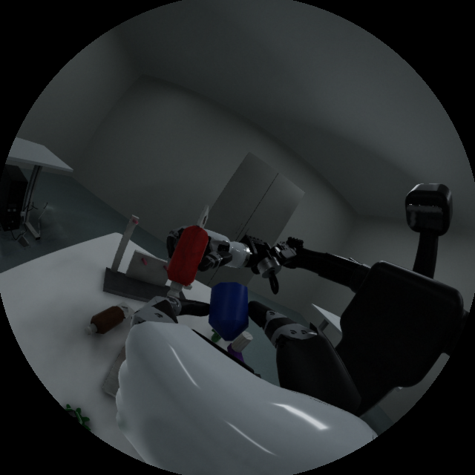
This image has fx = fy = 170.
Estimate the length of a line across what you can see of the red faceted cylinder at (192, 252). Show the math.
True size ≈ 3.6 cm
Opposite edges: (176, 246), (202, 256)
Size in pixels = √((202 - 176)² + (256 - 246)²) = 28 px
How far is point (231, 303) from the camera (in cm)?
10.8
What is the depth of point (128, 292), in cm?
34.9
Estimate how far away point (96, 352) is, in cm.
16.3
